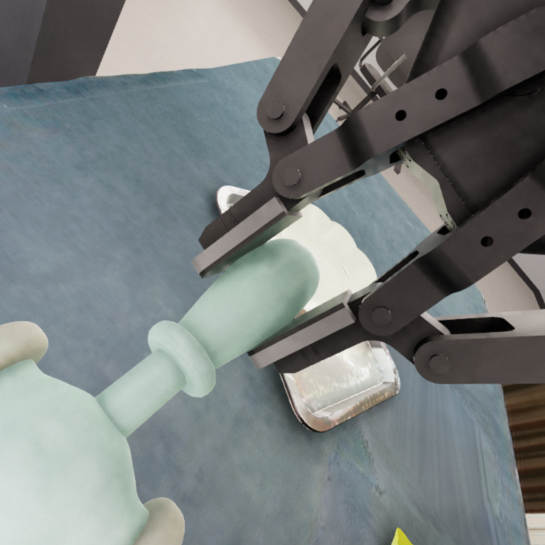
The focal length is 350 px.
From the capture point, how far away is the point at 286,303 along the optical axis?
117 millimetres

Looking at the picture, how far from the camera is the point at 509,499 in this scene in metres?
0.46

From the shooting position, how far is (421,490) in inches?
13.77

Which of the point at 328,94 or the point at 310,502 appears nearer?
the point at 328,94

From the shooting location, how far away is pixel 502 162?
3.46 inches

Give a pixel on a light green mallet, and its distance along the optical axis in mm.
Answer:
(19, 447), 68 mm

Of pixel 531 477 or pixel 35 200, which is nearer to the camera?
pixel 35 200

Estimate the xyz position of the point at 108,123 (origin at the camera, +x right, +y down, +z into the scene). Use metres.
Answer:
(-0.149, -0.134, 0.308)

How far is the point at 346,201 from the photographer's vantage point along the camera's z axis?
1.958ft

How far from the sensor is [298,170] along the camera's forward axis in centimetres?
10.0

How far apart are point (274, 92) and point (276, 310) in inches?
2.55

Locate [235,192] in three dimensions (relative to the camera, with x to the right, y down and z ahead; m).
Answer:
(-0.040, -0.083, 0.365)

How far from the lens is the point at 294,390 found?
28.0 centimetres

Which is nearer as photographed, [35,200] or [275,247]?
[275,247]

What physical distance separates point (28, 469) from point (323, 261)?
0.38 meters

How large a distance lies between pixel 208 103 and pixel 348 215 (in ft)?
0.87

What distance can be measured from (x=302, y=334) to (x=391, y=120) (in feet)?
0.20

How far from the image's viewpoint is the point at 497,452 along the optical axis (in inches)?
19.79
